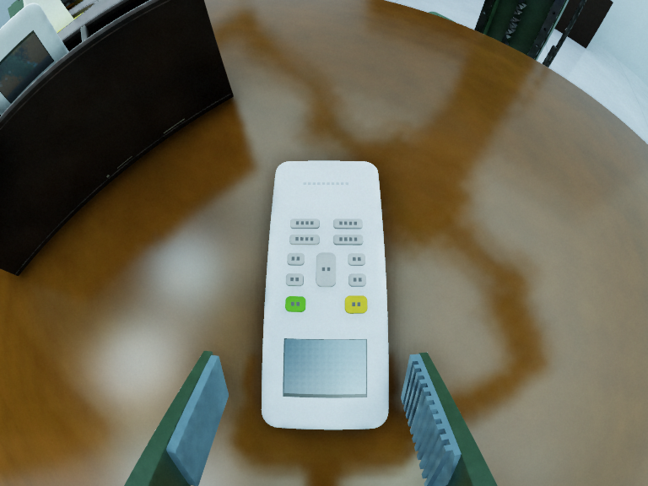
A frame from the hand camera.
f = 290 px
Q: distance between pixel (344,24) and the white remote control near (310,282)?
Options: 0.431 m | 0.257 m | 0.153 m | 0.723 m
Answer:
0.257 m
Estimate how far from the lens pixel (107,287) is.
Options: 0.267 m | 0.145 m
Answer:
0.145 m
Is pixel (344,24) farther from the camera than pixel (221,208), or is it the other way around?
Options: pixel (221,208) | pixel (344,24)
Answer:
pixel (344,24)
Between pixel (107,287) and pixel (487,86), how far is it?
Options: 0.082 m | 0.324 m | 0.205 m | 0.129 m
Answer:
0.324 m
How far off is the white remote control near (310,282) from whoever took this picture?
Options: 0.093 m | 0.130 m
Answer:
0.130 m
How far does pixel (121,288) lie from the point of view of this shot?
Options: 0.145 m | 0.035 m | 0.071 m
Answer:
0.145 m
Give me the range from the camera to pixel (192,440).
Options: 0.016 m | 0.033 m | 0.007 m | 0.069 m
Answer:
0.069 m
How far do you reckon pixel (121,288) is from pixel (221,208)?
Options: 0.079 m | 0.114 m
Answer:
0.079 m
